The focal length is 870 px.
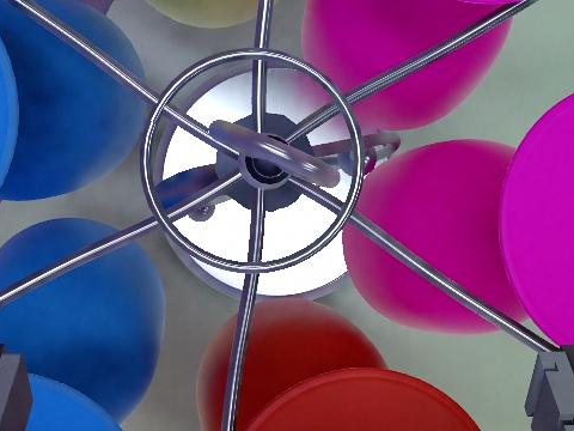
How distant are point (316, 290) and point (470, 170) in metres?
0.23

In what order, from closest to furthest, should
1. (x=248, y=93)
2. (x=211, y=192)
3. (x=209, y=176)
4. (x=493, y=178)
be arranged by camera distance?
1. (x=211, y=192)
2. (x=209, y=176)
3. (x=493, y=178)
4. (x=248, y=93)

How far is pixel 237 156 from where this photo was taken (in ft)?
0.72

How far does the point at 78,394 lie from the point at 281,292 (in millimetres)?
304

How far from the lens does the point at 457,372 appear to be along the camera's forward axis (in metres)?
0.54

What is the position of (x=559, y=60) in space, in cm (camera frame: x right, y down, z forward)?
(16.6, -9.4, 53.8)

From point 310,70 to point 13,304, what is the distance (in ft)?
0.47

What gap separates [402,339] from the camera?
53.9 centimetres

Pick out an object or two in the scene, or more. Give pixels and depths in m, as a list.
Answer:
- silver metal wine glass rack (280, 152): 0.171 m

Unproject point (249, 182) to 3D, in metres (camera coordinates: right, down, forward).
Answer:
(-0.009, -0.008, 0.215)

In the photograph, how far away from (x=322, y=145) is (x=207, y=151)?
10.63 inches

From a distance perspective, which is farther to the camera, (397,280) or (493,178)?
(397,280)

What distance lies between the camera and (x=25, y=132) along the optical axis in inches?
10.88

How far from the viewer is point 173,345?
535 millimetres

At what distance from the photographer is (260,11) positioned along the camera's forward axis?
220mm

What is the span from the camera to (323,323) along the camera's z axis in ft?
1.09

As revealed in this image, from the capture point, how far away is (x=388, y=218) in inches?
12.85

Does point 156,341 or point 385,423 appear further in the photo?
point 156,341
